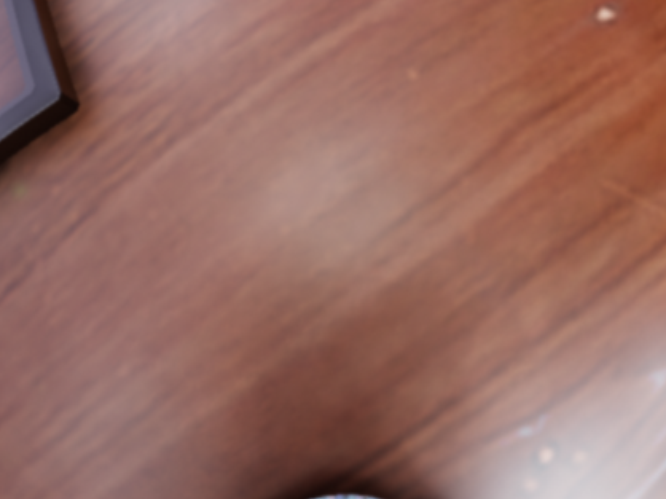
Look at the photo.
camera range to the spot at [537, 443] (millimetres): 94
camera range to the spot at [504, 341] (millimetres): 96
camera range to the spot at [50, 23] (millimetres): 102
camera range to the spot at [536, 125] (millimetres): 99
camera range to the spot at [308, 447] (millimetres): 96
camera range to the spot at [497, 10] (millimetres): 101
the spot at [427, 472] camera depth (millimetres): 95
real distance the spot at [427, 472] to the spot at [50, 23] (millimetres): 127
